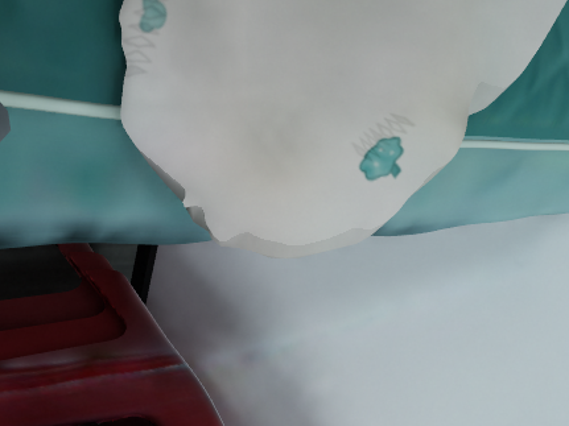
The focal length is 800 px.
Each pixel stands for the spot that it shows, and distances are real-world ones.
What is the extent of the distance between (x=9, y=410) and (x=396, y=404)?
333mm

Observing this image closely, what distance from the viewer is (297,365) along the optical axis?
2.697 feet

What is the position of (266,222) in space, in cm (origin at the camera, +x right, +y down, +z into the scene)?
(-0.5, 0.3, 21.3)

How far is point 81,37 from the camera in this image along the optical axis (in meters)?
0.189

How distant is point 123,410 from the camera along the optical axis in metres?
0.701

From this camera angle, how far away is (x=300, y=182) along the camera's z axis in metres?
0.205

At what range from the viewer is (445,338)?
677 millimetres

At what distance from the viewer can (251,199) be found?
0.680 ft

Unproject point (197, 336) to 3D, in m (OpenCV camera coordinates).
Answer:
(-0.104, 0.149, 0.960)

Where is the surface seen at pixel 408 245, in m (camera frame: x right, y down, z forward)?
(0.110, 0.030, 0.708)

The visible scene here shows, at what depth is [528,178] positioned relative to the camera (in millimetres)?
351

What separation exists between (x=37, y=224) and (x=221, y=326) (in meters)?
0.715

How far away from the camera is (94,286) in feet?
2.841

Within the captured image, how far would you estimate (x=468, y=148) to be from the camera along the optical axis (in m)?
0.311
